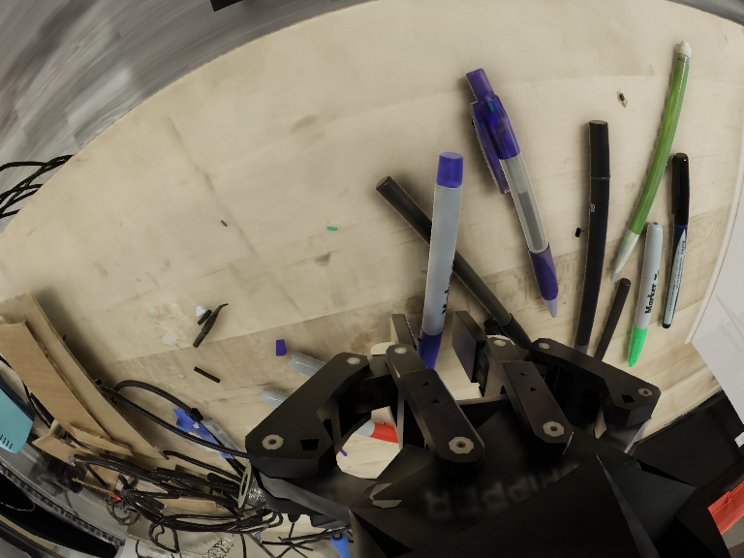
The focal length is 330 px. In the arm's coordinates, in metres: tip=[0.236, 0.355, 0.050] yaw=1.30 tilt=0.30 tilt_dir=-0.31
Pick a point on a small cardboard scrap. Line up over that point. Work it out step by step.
Small cardboard scrap: at (92, 440)
Where the gripper would land: (427, 325)
Gap right in the image ≈ -0.303 m
Gap up in the image ≈ -0.127 m
Image right, in the arm's axes = (cos(yaw), sin(yaw)) = (cos(1.30), sin(1.30)) = (0.267, 0.964)
Image up, in the arm's axes = (-sin(yaw), cos(yaw)) = (-0.964, 0.267)
Move = gap right * image right + gap up * image up = -0.303 * (0.267, 0.964) + (-0.127) * (-0.964, 0.267) = (0.042, -0.326) m
New position = tip + move = (0.236, 0.355) + (0.042, -0.326) = (0.278, 0.029) m
Length of the move = sqrt(0.042^2 + (-0.326)^2) = 0.329 m
Lined up to begin with (within 0.02 m)? 0.329 >= 0.02, so no
